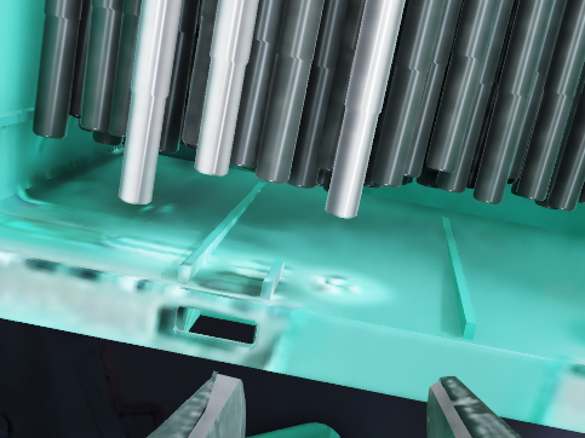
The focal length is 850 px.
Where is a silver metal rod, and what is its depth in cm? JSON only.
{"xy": [224, 41], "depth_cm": 21.8}
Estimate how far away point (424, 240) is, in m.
0.296
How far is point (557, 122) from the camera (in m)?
0.271
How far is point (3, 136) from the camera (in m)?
0.244
